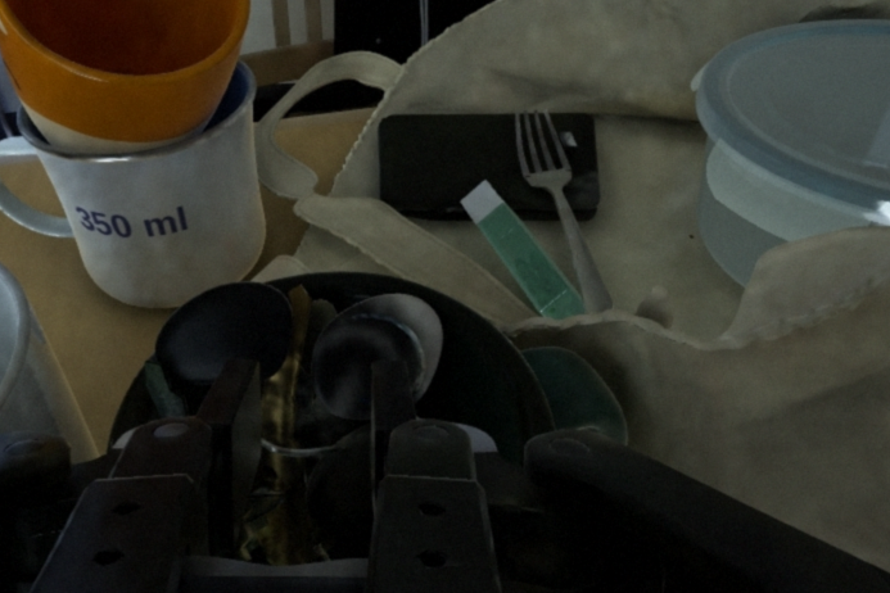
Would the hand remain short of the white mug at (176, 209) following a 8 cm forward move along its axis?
Yes.
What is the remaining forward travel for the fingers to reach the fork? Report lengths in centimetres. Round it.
21 cm.
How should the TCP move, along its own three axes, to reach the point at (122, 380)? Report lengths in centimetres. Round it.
Left 9 cm; down 4 cm; forward 14 cm.
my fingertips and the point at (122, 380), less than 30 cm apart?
Yes.
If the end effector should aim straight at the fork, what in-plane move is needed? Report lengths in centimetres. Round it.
Right 10 cm; up 4 cm.
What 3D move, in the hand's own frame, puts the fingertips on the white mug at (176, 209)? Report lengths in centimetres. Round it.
Left 6 cm; up 3 cm; forward 14 cm.
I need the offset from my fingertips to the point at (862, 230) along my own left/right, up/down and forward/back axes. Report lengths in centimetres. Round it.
Right 16 cm; up 3 cm; forward 7 cm.
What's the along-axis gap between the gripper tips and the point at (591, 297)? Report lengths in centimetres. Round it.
12 cm.
